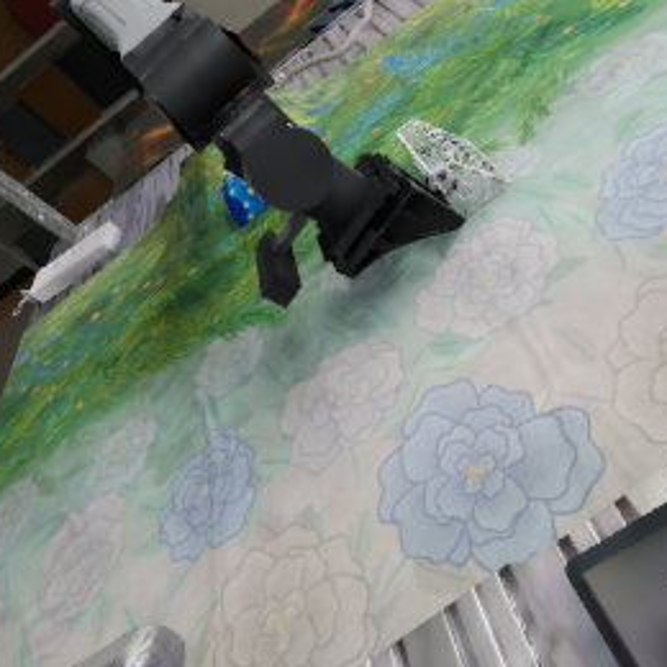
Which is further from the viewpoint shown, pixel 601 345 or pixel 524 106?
pixel 524 106

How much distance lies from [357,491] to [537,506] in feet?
0.46

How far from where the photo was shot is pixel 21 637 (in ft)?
1.88

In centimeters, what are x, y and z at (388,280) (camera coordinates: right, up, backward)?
(5.8, 5.3, -53.4)

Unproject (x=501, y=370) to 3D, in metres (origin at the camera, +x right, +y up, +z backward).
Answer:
(0.127, -0.026, -0.397)

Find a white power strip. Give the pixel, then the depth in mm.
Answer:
(98,247), 1024 mm

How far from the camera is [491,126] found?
574 mm

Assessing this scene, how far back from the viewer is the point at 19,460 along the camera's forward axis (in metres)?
0.79

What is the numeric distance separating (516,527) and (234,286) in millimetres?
483

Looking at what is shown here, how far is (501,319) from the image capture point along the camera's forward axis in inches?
16.65

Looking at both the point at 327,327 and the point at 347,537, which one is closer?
the point at 347,537

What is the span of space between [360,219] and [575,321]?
0.634 ft

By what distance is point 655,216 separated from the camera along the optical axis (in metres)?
0.38

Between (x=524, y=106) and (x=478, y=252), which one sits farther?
(x=524, y=106)

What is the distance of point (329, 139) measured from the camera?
793 millimetres

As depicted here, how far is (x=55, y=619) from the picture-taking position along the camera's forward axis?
21.87 inches

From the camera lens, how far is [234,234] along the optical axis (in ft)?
2.62

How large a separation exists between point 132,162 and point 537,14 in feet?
4.56
